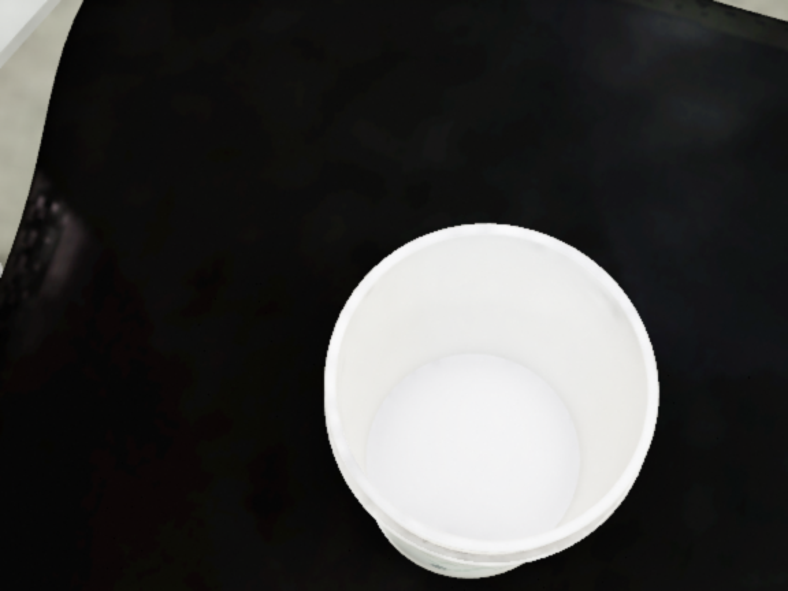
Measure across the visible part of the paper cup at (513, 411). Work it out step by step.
Physical size ~ 7.6 cm
Opposite edges: (372, 270), (609, 507)
Size in pixels = sqrt((609 - 372)**2 + (507 - 270)**2) = 335 px
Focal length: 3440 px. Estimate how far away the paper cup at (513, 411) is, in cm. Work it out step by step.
Distance = focal length * physical size / size in pixels = 3440 * 7.6 / 335 = 78.0 cm
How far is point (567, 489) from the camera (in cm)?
84.7
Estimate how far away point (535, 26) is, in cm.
89.8
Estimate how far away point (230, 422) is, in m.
0.87
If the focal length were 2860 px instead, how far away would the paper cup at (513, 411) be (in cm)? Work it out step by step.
Distance = focal length * physical size / size in pixels = 2860 * 7.6 / 335 = 64.9 cm
